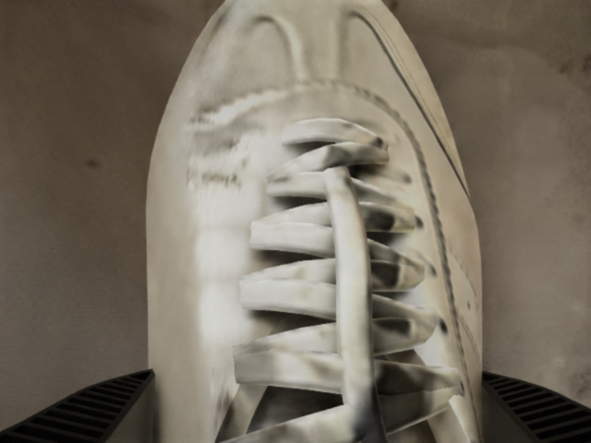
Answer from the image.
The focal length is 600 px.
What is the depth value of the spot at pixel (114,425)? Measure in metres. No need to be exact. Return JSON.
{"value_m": 0.12}
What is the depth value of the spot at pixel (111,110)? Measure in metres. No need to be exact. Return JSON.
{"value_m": 0.26}
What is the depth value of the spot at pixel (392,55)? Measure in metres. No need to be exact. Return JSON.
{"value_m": 0.17}
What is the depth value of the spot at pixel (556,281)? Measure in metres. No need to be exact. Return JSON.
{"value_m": 0.23}
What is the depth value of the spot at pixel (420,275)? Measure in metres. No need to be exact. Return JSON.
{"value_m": 0.13}
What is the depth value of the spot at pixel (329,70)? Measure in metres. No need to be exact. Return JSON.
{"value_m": 0.16}
